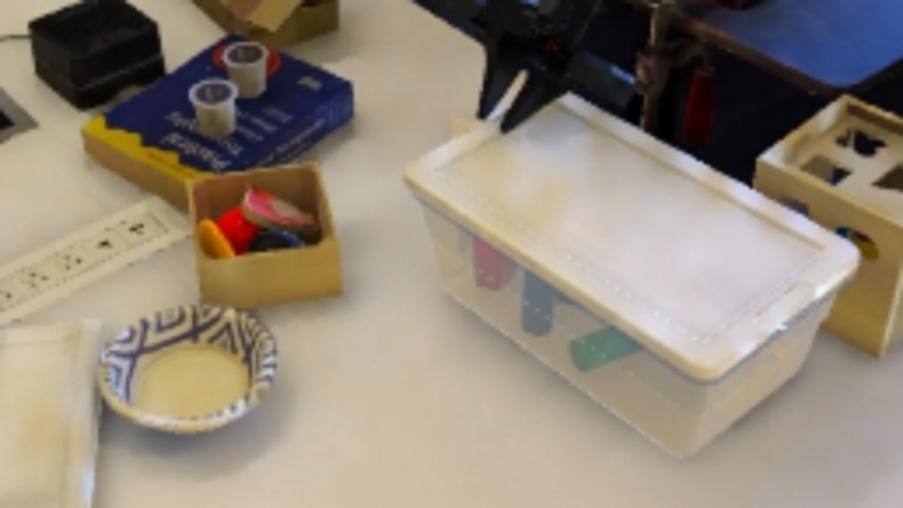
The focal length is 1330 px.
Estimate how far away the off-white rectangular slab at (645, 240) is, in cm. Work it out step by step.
Actual size ≈ 33.4 cm
Edges: (455, 138), (797, 322)
Size in the image = √((797 - 455)² + (322 - 138)²) = 388 px
Distance from the camera = focal length · actual size / size in the image = 1330 · 33.4 / 388 = 114.5 cm
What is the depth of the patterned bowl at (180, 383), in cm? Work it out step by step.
Actual size ≈ 15.0 cm
Edges: (98, 367), (275, 367)
Size in the image = 275 - 98 = 177 px
Distance from the camera = focal length · actual size / size in the image = 1330 · 15.0 / 177 = 112.7 cm
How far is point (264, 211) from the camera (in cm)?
126.4
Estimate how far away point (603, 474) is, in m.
1.051
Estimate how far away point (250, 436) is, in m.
1.105
